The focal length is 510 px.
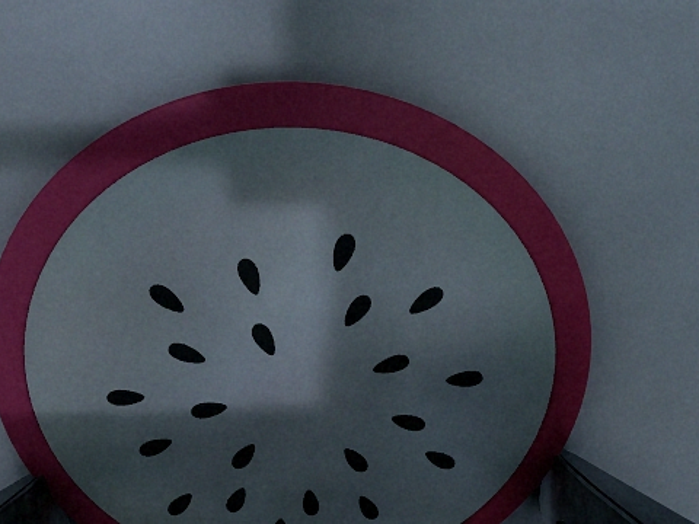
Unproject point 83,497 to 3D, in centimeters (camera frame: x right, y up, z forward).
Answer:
(-4.8, -4.2, 9.0)

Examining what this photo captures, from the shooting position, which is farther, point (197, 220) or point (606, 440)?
point (606, 440)

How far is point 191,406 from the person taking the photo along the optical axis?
0.09 metres

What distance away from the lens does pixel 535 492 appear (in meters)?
0.10

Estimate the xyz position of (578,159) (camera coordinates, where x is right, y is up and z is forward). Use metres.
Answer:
(0.033, 0.015, 0.077)

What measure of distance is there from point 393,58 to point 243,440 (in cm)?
6.6

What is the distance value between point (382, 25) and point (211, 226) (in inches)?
1.41

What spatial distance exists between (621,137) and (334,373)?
56 millimetres

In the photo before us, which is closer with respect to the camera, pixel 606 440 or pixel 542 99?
pixel 542 99

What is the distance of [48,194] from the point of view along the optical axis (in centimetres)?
6.9

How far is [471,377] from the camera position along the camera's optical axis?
3.40 inches

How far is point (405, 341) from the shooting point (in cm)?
8.3

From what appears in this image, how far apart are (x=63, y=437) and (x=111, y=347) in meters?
0.02

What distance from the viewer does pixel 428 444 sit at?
92 millimetres

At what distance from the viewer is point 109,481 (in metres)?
0.09

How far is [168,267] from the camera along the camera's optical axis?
75mm
